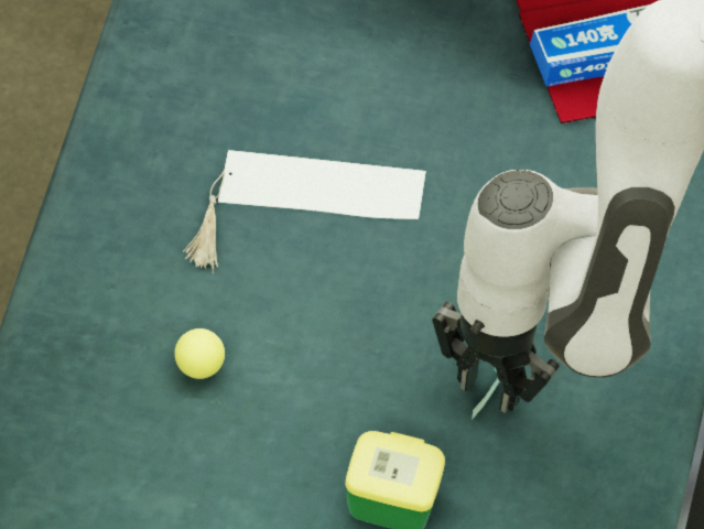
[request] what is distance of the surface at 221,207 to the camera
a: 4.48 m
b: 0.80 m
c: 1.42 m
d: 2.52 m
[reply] a
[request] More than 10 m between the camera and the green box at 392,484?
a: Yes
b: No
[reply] b
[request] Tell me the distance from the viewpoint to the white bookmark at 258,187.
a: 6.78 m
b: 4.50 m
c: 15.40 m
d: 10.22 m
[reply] b
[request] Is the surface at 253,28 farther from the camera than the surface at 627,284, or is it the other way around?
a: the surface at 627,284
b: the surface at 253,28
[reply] b
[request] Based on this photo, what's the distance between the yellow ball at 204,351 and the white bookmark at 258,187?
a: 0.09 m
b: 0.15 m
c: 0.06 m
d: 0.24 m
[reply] d
